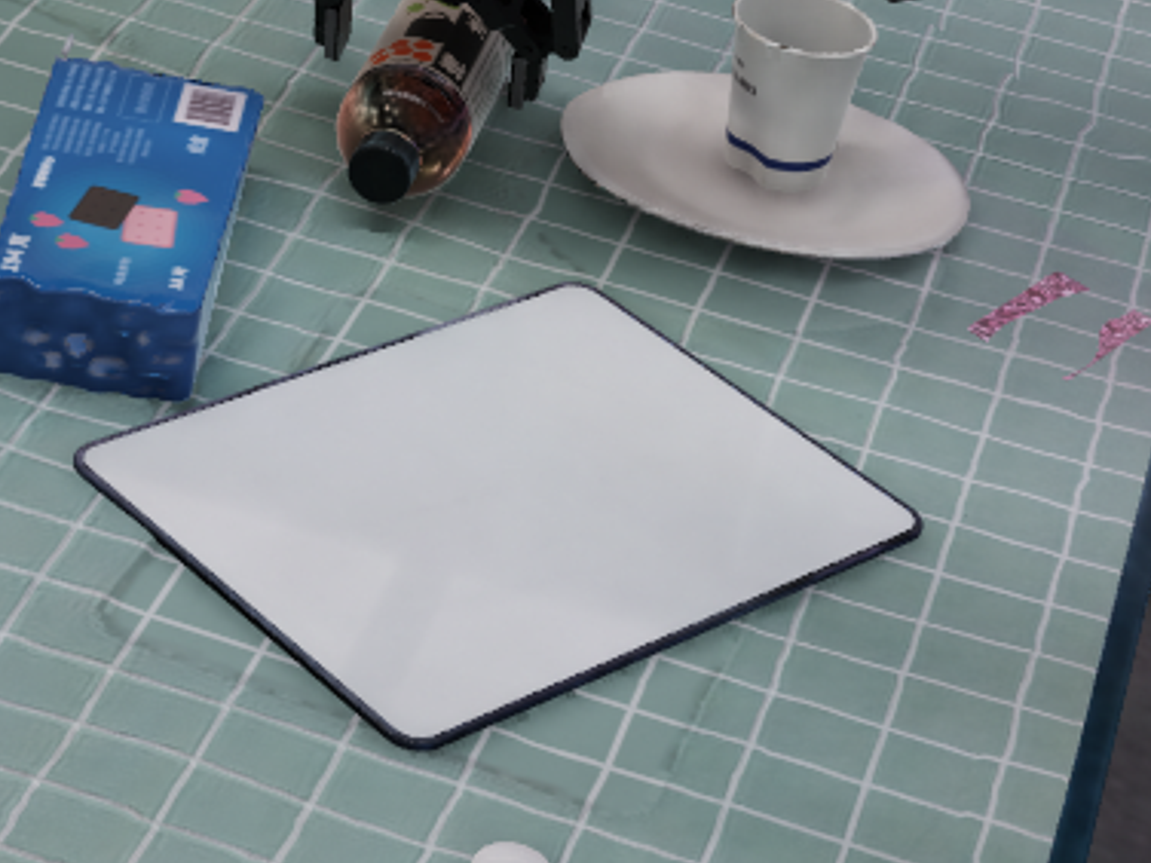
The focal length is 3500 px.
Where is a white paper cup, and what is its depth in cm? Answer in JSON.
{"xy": [800, 123], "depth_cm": 168.0}
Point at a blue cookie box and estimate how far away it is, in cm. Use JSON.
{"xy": [117, 139], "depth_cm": 155.6}
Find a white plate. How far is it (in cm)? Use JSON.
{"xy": [867, 194], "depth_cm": 172.3}
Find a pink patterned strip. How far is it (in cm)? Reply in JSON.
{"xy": [1033, 298], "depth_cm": 166.3}
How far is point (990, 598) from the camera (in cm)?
145.1
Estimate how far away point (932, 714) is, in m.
1.377
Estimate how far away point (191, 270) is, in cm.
147.2
